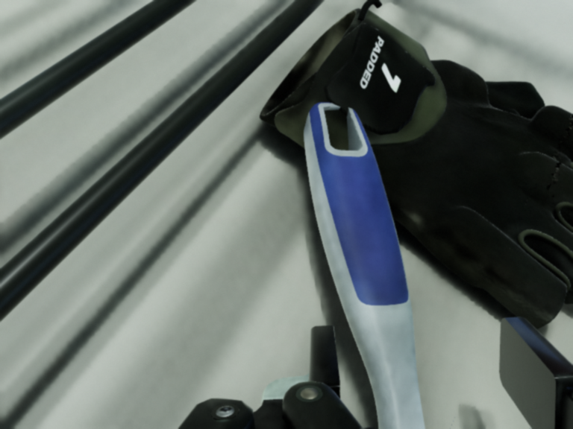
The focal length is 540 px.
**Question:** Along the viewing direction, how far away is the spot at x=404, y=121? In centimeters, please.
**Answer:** Roughly 23.2 centimeters.

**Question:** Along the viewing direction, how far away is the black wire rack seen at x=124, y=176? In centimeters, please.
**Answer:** Roughly 15.6 centimeters.

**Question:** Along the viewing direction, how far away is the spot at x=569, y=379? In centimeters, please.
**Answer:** Roughly 12.6 centimeters.

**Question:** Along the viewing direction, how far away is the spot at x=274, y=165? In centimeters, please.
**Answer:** Roughly 23.6 centimeters.

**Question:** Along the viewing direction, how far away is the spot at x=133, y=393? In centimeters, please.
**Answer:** Roughly 16.4 centimeters.

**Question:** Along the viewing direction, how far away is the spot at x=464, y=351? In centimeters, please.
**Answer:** Roughly 20.3 centimeters.

